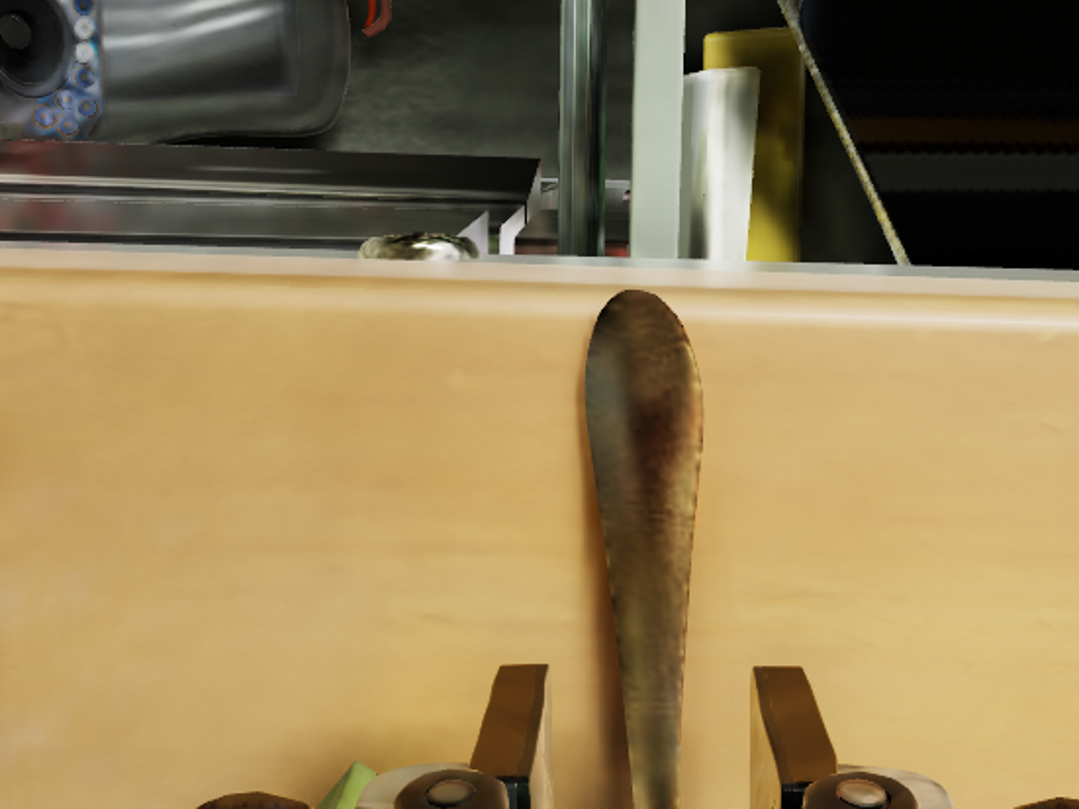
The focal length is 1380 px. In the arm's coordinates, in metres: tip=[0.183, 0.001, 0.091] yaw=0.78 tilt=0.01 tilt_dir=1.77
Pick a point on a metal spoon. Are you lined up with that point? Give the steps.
Metal spoon: at (651, 610)
Spot straight below the gripper: (645, 671)
Gap right in the image ≈ 0.001 m
Gap up in the image ≈ 0.009 m
Image right, in the arm's axes = (cos(yaw), sin(yaw)) = (cos(0.78), sin(0.78)) = (0.711, 0.703)
Image up, in the arm's axes = (-sin(yaw), cos(yaw)) = (-0.703, 0.711)
Move = gap right × image right + gap up × image up = 0.001 × (0.711, 0.703) + 0.009 × (-0.703, 0.711) = (-0.006, 0.007) m
New position = tip + move = (0.183, 0.001) + (-0.006, 0.007) = (0.177, 0.008) m
Length of the move = √((-0.006)² + 0.007²) = 0.009 m
Lined up (within 0.02 m)? 0.009 < 0.02, so yes
